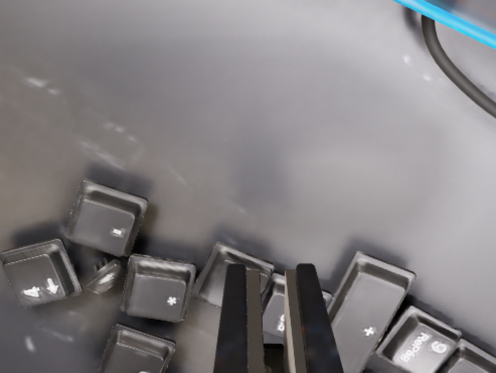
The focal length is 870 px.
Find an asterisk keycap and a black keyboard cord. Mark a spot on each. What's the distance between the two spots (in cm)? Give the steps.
Asterisk keycap: pixel (169, 300), depth ≈ 23.0 cm
Black keyboard cord: pixel (436, 48), depth ≈ 20.0 cm
Difference in the image plane ≈ 9.0 cm
Depth difference = 23.0 - 20.0 = 3.0 cm
Distance = sqrt(difference in the image plane^2 + depth difference^2) = sqrt(9.0^2 + 3.0^2) = 9.5 cm
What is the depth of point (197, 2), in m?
0.21
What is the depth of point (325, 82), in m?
0.22
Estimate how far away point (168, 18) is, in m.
0.21
